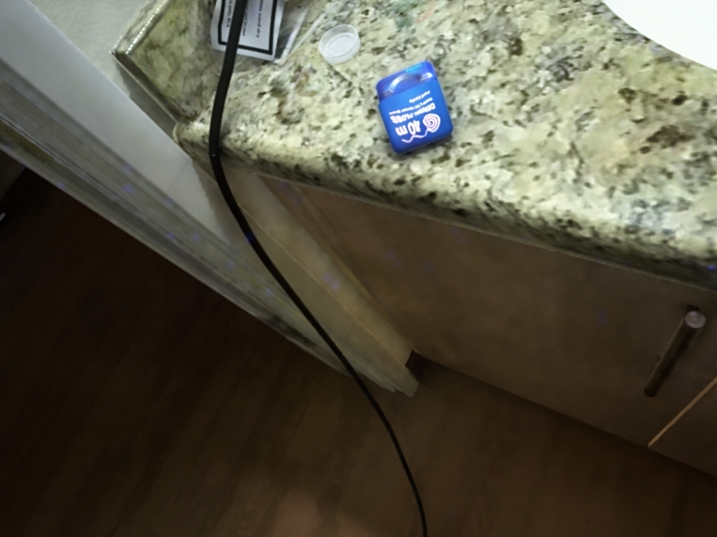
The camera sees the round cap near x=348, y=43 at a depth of 392 millimetres.
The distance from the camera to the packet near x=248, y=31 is 403 millimetres.
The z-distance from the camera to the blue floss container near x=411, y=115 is 313 millimetres.
